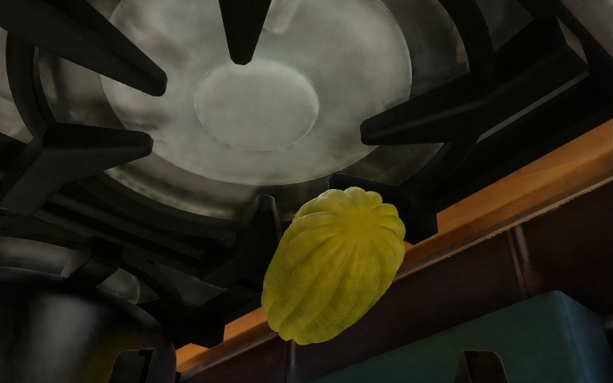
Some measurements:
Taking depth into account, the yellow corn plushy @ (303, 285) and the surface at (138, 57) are 0.06 meters apart.
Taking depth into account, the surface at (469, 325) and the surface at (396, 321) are 0.07 meters apart.
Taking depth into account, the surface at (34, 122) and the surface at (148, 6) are 0.04 meters apart.
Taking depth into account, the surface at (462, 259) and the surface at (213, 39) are 0.15 meters apart.
